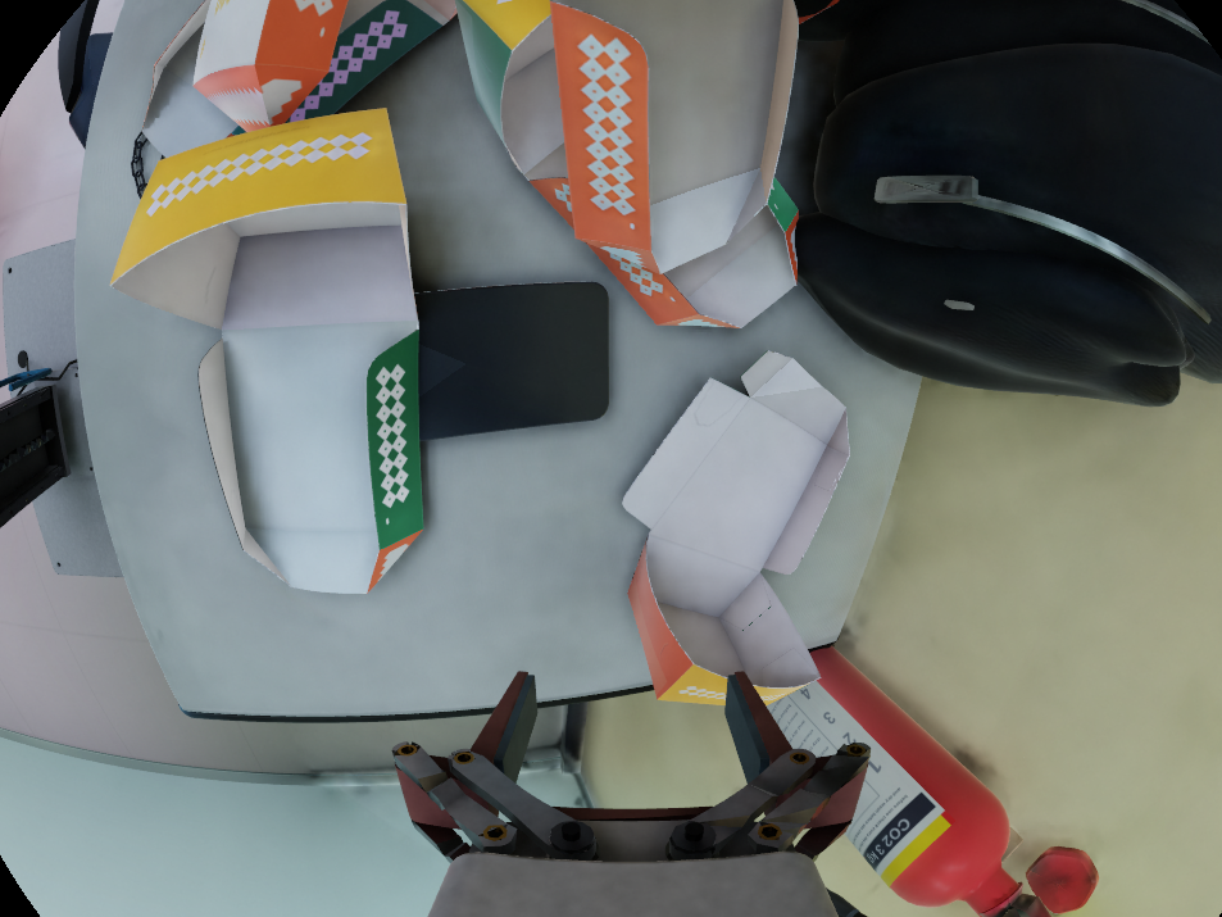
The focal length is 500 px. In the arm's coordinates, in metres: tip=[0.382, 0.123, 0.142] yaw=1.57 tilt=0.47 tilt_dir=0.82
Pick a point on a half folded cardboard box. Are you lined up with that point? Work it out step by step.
Half folded cardboard box: at (691, 608)
Where the gripper would land: (565, 550)
Gap right in the picture: about 0.090 m
Gap up in the picture: about -0.068 m
Picture right, in the arm's axes = (cos(yaw), sin(yaw)) = (cos(1.57), sin(1.57)) = (0.001, 1.000)
Picture up, in the arm's axes = (-sin(yaw), cos(yaw)) = (-1.000, 0.001)
Move = gap right * picture right + gap up * picture up = 0.090 * (0.001, 1.000) + (-0.068) * (-1.000, 0.001) = (0.068, 0.090) m
Target = tip + move = (0.382, 0.123) + (0.068, 0.090) = (0.450, 0.213) m
Distance to move = sqrt(0.068^2 + 0.090^2) = 0.113 m
Lined up (within 0.02 m)? 0.113 >= 0.02, so no
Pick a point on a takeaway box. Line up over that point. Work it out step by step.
Takeaway box: at (301, 414)
Where the gripper would land: (565, 550)
Gap right in the picture: about -0.134 m
Gap up in the picture: about 0.108 m
Picture right, in the arm's axes = (cos(yaw), sin(yaw)) = (cos(1.57), sin(1.57)) = (0.001, 1.000)
Picture up, in the arm's axes = (-sin(yaw), cos(yaw)) = (-1.000, 0.001)
Move = gap right * picture right + gap up * picture up = -0.134 * (0.001, 1.000) + 0.108 * (-1.000, 0.001) = (-0.108, -0.134) m
Target = tip + move = (0.382, 0.123) + (-0.108, -0.134) = (0.274, -0.011) m
Distance to move = sqrt((-0.108)^2 + (-0.134)^2) = 0.172 m
Lined up to begin with (within 0.02 m)? 0.172 >= 0.02, so no
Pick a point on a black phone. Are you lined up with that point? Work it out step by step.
Black phone: at (527, 341)
Where the gripper would land: (565, 550)
Gap right in the picture: about -0.016 m
Gap up in the picture: about 0.129 m
Picture right, in the arm's axes = (cos(yaw), sin(yaw)) = (cos(1.57), sin(1.57)) = (0.001, 1.000)
Picture up, in the arm's axes = (-sin(yaw), cos(yaw)) = (-1.000, 0.001)
Move = gap right * picture right + gap up * picture up = -0.016 * (0.001, 1.000) + 0.129 * (-1.000, 0.001) = (-0.129, -0.016) m
Target = tip + move = (0.382, 0.123) + (-0.129, -0.016) = (0.253, 0.107) m
Distance to move = sqrt((-0.129)^2 + (-0.016)^2) = 0.130 m
Lined up (within 0.02 m)? 0.130 >= 0.02, so no
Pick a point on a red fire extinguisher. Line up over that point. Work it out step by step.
Red fire extinguisher: at (922, 802)
Where the gripper would land: (565, 550)
Gap right in the picture: about 0.206 m
Gap up in the picture: about -0.168 m
Picture right, in the arm's axes = (cos(yaw), sin(yaw)) = (cos(1.57), sin(1.57)) = (0.001, 1.000)
Picture up, in the arm's axes = (-sin(yaw), cos(yaw)) = (-1.000, 0.001)
Move = gap right * picture right + gap up * picture up = 0.206 * (0.001, 1.000) + (-0.168) * (-1.000, 0.001) = (0.168, 0.206) m
Target = tip + move = (0.382, 0.123) + (0.168, 0.206) = (0.550, 0.329) m
Distance to move = sqrt(0.168^2 + 0.206^2) = 0.266 m
Lined up to begin with (within 0.02 m)? 0.266 >= 0.02, so no
